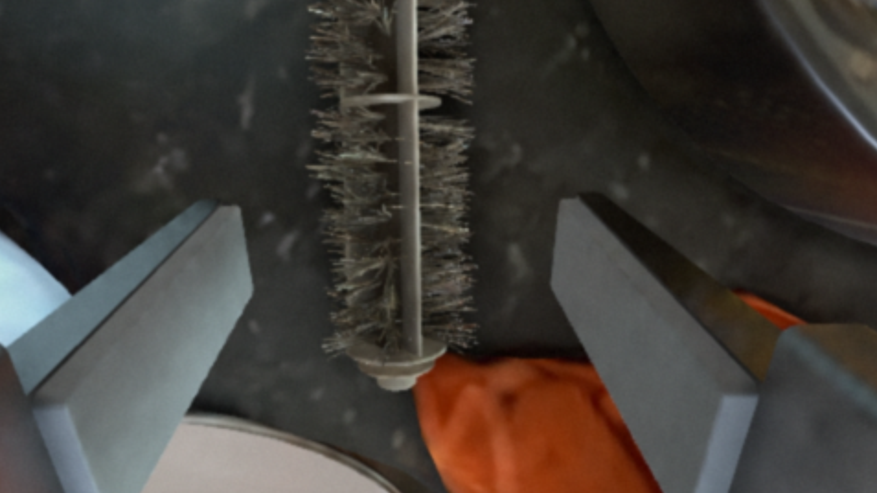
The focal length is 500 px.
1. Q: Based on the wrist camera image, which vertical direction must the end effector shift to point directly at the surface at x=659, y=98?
Up.
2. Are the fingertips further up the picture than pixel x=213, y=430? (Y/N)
Y.
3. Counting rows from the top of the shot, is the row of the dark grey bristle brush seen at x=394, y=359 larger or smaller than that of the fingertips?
Larger.
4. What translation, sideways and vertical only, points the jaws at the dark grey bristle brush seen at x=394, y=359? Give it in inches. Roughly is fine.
0 inches to the left, 2 inches down.
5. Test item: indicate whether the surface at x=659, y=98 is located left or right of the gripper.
Right.
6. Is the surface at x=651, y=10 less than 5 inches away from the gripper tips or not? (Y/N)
Y.
